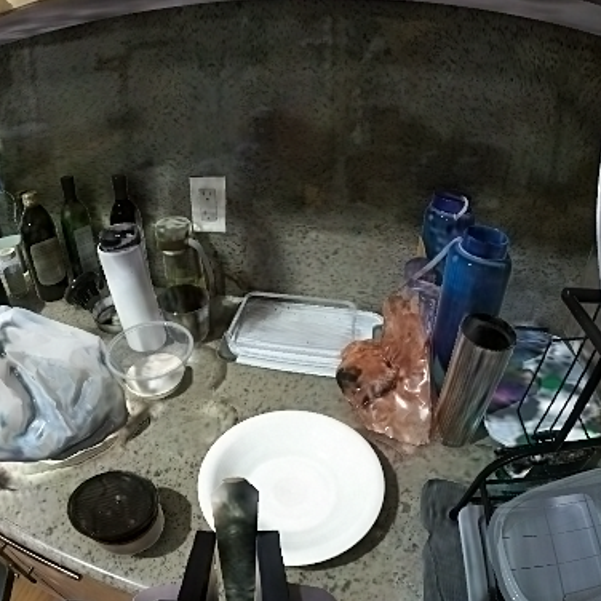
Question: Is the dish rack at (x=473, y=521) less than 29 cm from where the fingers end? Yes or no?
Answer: No

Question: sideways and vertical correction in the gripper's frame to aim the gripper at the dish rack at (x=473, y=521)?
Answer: Right: 25.1 cm; down: 17.4 cm

